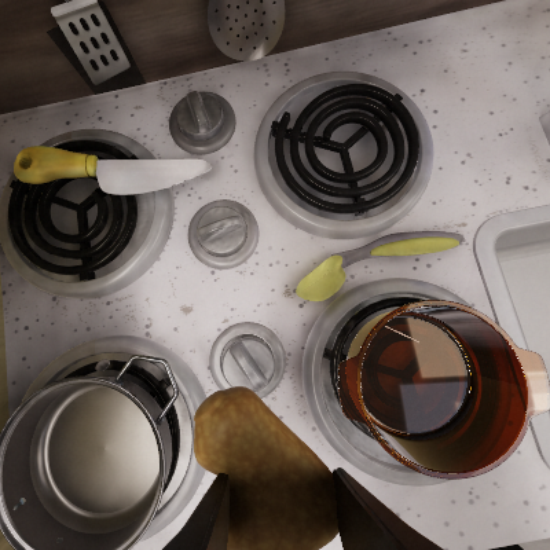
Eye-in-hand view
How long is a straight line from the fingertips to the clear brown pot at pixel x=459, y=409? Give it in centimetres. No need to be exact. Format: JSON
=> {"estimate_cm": 14}
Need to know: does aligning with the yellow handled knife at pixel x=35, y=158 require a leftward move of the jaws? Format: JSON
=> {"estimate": true}
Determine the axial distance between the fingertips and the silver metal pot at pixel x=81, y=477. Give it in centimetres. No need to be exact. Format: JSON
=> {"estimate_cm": 5}
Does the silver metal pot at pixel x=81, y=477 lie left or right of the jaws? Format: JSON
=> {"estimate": "left"}
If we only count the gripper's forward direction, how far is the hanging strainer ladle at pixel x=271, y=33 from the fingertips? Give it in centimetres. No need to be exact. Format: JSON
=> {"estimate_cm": 21}
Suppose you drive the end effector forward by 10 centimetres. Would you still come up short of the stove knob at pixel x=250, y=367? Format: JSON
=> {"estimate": false}
